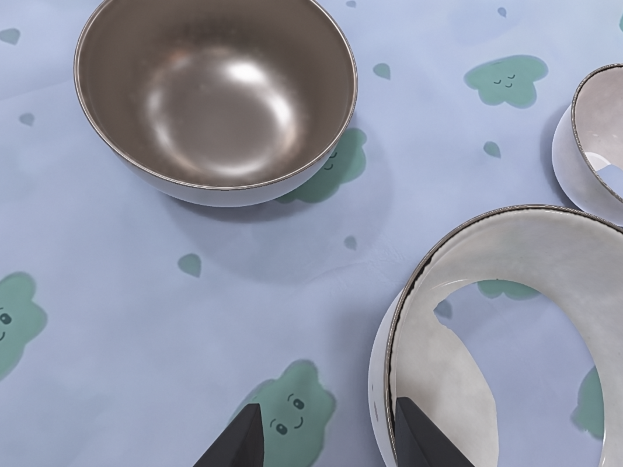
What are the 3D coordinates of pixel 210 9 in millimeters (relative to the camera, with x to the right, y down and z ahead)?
(-57, -126, 246)

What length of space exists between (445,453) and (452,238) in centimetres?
12.1

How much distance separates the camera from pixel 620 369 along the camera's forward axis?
0.23 metres

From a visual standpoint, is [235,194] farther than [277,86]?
No

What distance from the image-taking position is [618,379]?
23.1 centimetres

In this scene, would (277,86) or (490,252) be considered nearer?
(490,252)

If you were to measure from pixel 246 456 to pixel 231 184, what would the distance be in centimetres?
17.3

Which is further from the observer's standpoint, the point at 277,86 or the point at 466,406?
the point at 277,86

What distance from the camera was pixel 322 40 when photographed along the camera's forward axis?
23.7cm

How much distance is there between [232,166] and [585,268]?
0.20 meters

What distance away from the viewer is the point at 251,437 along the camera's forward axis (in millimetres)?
89

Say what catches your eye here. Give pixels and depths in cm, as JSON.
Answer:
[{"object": "small metallic bowl", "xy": [218, 97], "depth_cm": 26.2}]

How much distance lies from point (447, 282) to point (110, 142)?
0.19 meters

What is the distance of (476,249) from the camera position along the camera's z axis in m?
0.23

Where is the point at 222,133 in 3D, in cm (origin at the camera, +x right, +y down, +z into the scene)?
(-5.2, -5.8, 25.5)

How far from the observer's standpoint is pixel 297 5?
233 millimetres

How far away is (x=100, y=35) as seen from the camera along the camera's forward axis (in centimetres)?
21.1

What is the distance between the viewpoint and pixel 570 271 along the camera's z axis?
0.23 m
